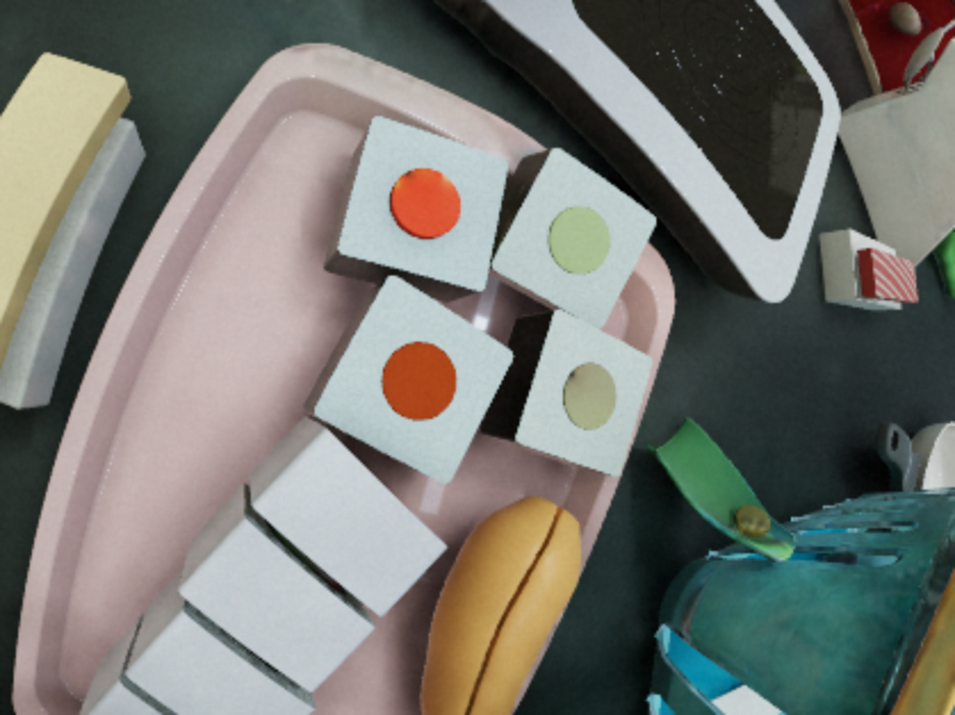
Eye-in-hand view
**Q: distance between the white sushi slice near 347,538 and the toy omelette near 76,103?**
~0.111 m

**check: width of the white sushi slice near 347,538 < 0.04 m? Answer yes or no.**
yes

